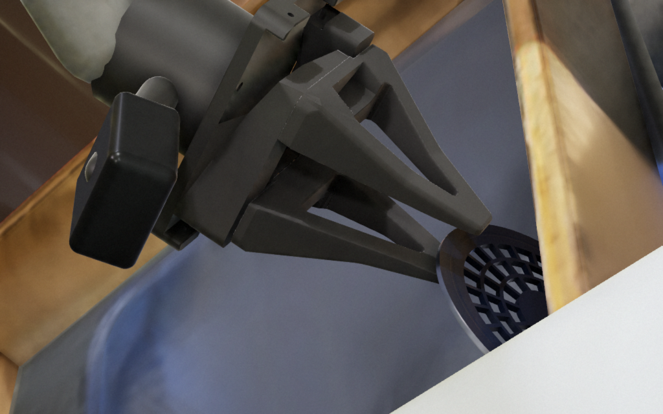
nearest to cam (point (53, 236)|point (456, 309)) - point (456, 309)
the black slotted disc located at (454, 292) depth estimate - 676 millimetres
point (441, 176) / the black slotted disc located at (454, 292) distance - 43 millimetres
point (539, 66) depth estimate - 772 millimetres
point (611, 188) z distance from camera - 738 millimetres
camera-to-point (441, 176) distance - 688 millimetres
Euclidean distance point (180, 90) to point (539, 66) - 166 millimetres
